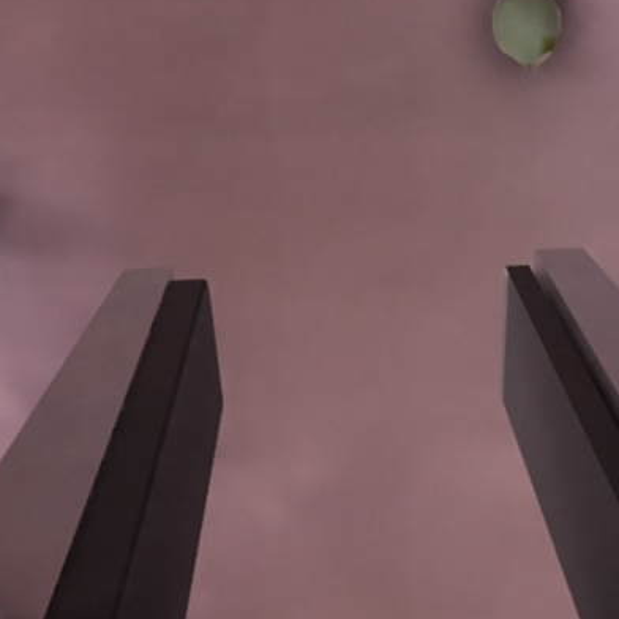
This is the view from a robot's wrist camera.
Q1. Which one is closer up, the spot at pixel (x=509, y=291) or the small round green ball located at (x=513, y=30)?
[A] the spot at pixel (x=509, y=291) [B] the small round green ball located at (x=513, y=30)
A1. [A]

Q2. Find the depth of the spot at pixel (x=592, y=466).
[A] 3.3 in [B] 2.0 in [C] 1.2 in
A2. [B]

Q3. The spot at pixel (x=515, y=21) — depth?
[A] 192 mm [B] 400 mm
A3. [A]

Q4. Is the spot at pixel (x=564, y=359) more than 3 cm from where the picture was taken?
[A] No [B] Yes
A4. [B]

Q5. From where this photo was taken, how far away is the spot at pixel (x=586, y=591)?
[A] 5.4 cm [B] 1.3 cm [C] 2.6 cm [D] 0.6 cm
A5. [A]

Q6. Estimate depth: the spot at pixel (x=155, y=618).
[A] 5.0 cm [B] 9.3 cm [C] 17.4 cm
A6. [A]

